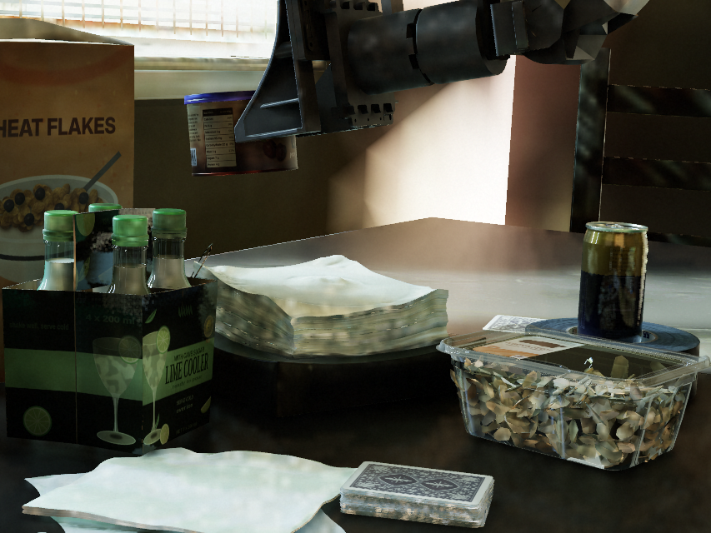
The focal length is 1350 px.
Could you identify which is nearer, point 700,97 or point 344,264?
point 344,264

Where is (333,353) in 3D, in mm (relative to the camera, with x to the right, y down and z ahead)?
(-18, 73, 1125)

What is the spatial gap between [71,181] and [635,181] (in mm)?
1448

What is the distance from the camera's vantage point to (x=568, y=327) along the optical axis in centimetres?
123.7

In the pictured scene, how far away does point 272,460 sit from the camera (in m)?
0.926

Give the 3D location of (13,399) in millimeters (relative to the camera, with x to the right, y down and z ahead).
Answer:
(-247, 96, 974)

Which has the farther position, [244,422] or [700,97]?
[700,97]

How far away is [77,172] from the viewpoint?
1.169m

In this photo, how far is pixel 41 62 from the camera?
3.690ft

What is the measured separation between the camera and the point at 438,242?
211.3 centimetres

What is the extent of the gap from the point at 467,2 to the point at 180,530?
418mm

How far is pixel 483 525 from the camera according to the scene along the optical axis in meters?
0.841

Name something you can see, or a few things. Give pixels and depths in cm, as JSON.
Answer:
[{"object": "white paper napkins", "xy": [192, 503], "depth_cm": 83.9}]

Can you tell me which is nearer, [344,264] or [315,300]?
[315,300]

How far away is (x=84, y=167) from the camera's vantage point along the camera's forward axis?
1.174 metres

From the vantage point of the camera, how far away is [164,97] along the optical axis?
99.28 inches

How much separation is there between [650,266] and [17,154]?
1.103 m

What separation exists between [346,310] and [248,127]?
193 millimetres
